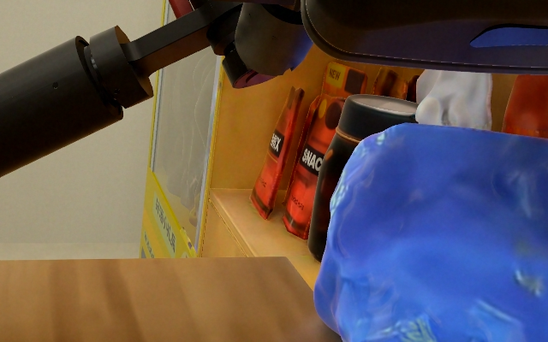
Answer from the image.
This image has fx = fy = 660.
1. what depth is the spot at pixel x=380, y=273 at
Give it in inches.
I'd estimate 17.8 in.
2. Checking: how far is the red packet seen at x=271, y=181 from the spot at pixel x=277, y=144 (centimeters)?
Approximately 5.7 cm.
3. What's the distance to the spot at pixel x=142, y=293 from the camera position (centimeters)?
The camera is 57.8 cm from the spot at pixel x=142, y=293.
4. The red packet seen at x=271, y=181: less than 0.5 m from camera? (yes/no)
No.
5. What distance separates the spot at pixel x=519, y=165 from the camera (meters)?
Around 0.572 m.
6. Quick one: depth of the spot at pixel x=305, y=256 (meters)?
The spot at pixel x=305, y=256 sits about 0.815 m away.
